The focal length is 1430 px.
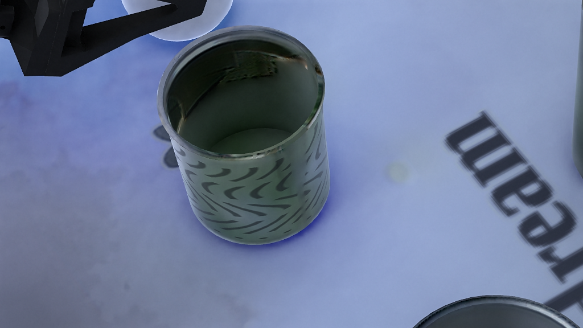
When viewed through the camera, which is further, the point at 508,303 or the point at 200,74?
the point at 200,74

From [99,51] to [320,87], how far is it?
10.9 cm

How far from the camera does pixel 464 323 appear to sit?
1.794 feet

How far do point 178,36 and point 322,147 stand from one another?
12.8cm

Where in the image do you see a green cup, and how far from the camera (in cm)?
[251,175], 62.9 cm

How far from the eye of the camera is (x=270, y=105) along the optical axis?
0.700 m

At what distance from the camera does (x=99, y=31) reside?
2.187 ft

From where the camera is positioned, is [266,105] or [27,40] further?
[266,105]

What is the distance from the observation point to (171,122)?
2.152 ft

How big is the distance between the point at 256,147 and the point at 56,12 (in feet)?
0.434

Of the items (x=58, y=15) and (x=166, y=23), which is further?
(x=166, y=23)

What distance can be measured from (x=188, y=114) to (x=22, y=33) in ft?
0.282

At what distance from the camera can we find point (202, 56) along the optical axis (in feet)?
2.173

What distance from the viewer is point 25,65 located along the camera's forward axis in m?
0.655

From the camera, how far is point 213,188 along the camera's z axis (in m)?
0.644

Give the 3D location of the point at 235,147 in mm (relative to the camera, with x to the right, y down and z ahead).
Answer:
(-28, -8, 711)

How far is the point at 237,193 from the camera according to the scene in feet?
2.102

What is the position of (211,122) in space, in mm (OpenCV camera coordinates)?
(-39, -21, 699)
